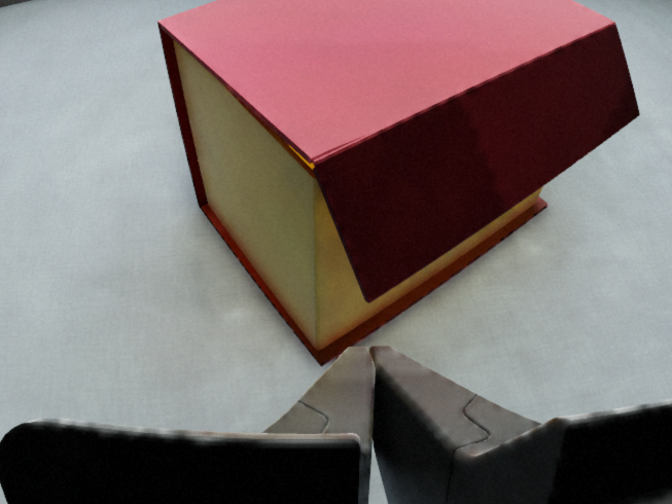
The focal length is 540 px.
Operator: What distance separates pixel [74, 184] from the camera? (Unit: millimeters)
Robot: 255 mm.
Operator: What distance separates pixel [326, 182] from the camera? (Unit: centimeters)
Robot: 12.1 cm.
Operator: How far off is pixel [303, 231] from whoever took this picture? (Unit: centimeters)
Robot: 15.1 cm.
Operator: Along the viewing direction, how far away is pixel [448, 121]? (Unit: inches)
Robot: 5.3 in.
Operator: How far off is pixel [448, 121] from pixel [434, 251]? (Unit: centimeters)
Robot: 3.4 cm.
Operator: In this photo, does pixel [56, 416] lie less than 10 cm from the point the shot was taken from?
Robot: Nope.
